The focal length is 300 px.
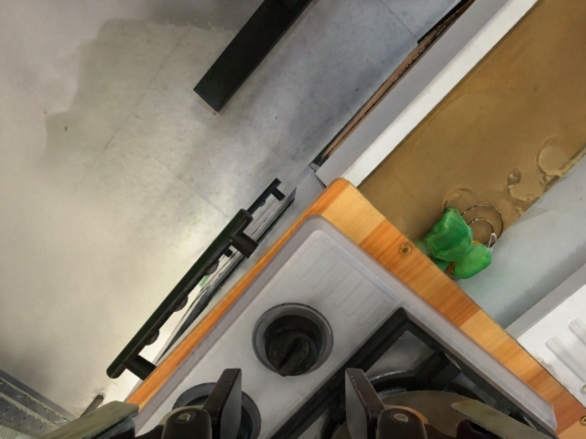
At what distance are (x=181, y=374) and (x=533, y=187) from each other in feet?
1.09

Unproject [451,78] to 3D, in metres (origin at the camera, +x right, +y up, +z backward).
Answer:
(0.094, 0.084, -0.177)

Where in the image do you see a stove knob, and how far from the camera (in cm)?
(293,333), 16.9 cm

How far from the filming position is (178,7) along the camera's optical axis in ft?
2.19

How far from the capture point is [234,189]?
0.76m

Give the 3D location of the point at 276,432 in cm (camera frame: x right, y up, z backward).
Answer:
(-1.1, -14.1, -19.8)

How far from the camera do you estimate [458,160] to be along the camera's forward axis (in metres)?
0.27

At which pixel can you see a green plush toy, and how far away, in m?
(445, 236), 0.252 m

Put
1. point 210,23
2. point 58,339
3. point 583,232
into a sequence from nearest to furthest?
point 583,232
point 210,23
point 58,339

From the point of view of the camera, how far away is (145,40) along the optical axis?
0.68 metres

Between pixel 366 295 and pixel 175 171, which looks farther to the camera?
pixel 175 171

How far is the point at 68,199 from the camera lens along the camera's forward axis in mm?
764

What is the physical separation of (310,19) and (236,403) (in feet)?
2.51

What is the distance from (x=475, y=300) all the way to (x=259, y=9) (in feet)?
2.19

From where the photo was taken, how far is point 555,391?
0.21 m

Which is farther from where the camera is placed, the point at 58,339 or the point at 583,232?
the point at 58,339

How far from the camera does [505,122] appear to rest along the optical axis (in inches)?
10.15

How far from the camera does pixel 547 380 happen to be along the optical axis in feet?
0.69

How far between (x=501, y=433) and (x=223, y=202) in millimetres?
739
